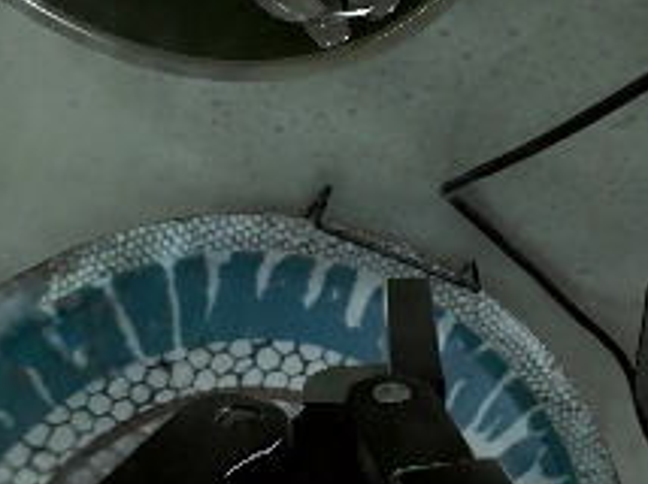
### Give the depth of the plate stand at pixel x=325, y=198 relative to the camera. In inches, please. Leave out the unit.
19.6

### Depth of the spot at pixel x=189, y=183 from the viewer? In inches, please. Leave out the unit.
20.7

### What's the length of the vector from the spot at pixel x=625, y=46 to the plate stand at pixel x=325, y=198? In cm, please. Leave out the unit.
15.5

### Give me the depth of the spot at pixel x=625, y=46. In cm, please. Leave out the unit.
41.6

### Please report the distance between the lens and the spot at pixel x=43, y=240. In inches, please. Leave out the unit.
23.1

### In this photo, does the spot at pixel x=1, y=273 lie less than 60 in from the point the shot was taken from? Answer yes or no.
yes

